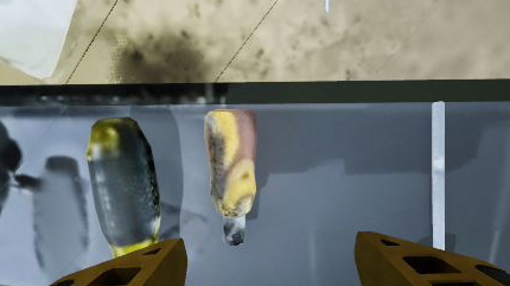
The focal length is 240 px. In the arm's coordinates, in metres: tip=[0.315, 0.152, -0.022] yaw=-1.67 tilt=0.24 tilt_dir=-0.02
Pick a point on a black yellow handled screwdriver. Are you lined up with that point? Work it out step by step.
Black yellow handled screwdriver: pixel (126, 196)
Where the gripper would land: (268, 181)
Offset right in the image ~ -0.079 m
Offset up in the image ~ 0.006 m, after correcting for the viewing angle (in raw pixels, the point is below the landing spot)
Image right, in the arm's axes = (cos(yaw), sin(yaw)) = (cos(-1.67), sin(-1.67)) = (-0.099, -0.995)
Image up, in the arm's axes = (-sin(yaw), cos(yaw)) = (0.995, -0.099)
Move = offset right * image right + offset up * image up = -0.079 * (-0.099, -0.995) + 0.006 * (0.995, -0.099) = (0.014, 0.078) m
Target = tip + move = (0.315, 0.152) + (0.014, 0.078) = (0.329, 0.230) m
Distance to move = sqrt(0.014**2 + 0.078**2) = 0.079 m
Lined up (within 0.02 m)? 0.079 >= 0.02, so no
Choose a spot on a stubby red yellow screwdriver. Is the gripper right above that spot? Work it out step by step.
Stubby red yellow screwdriver: pixel (222, 133)
Where the gripper would land: (268, 181)
Offset right in the image ~ -0.023 m
Offset up in the image ~ 0.039 m
Image right, in the arm's axes = (cos(yaw), sin(yaw)) = (cos(-1.67), sin(-1.67)) = (-0.099, -0.995)
Image up, in the arm's axes = (-sin(yaw), cos(yaw)) = (0.995, -0.099)
Move = offset right * image right + offset up * image up = -0.023 * (-0.099, -0.995) + 0.039 * (0.995, -0.099) = (0.041, 0.019) m
Target = tip + move = (0.315, 0.152) + (0.041, 0.019) = (0.356, 0.171) m
Distance to move = sqrt(0.041**2 + 0.019**2) = 0.045 m
Lined up (within 0.02 m)? 0.045 >= 0.02, so no
